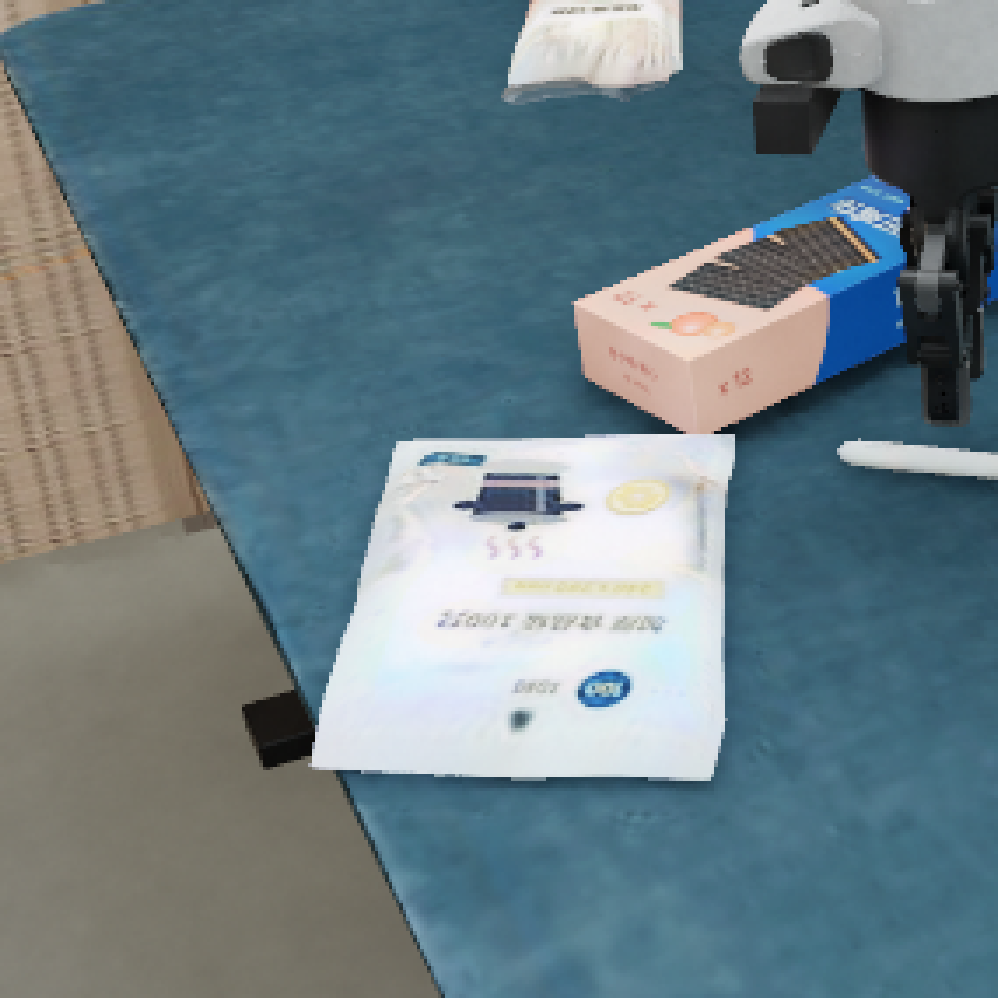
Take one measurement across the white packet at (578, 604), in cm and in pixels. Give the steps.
Real size: about 16.9 cm
Opposite edges: (357, 601), (724, 607)
Size in pixels = sqrt((724 - 357)^2 + (607 - 601)^2) = 367 px
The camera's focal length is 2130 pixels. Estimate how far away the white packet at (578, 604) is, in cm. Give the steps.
Depth = focal length * real size / size in pixels = 2130 * 16.9 / 367 = 98.1 cm
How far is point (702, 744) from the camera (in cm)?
87.3
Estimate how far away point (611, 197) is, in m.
1.34
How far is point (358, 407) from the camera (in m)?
1.15
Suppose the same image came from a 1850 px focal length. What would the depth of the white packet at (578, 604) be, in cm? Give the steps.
Depth = focal length * real size / size in pixels = 1850 * 16.9 / 367 = 85.2 cm
